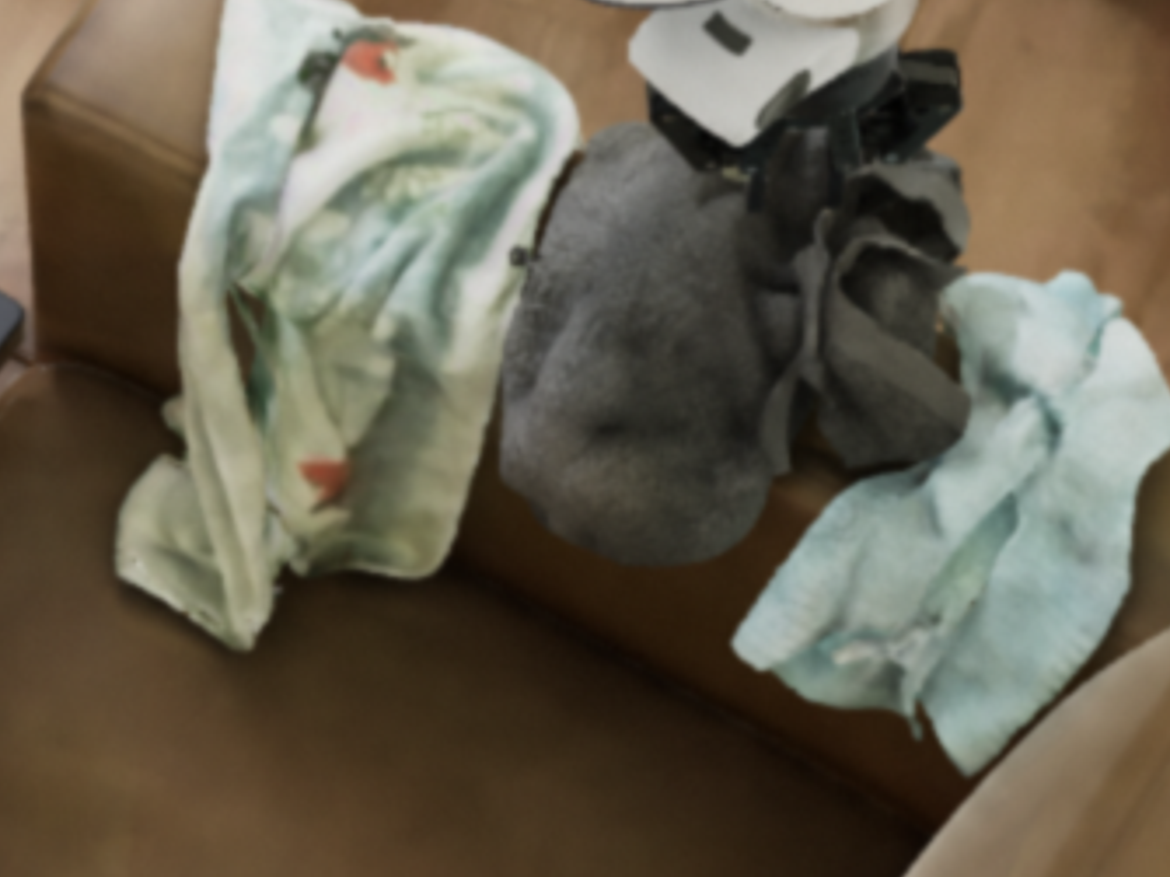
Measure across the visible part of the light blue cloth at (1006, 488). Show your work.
Real size ≈ 21.3 cm
Edge pixels: (875, 708), (1120, 300)
Size in the image = √((1120 − 875)² + (708 − 300)²) = 476 px
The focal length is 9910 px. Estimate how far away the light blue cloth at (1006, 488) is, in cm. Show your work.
Depth = focal length × real size / size in the image = 9910 × 21.3 / 476 = 443.5 cm
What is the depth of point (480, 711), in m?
4.61
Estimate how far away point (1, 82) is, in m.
5.29
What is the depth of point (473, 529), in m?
4.62
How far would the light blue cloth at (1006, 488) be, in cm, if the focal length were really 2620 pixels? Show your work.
Depth = focal length × real size / size in the image = 2620 × 21.3 / 476 = 117.2 cm
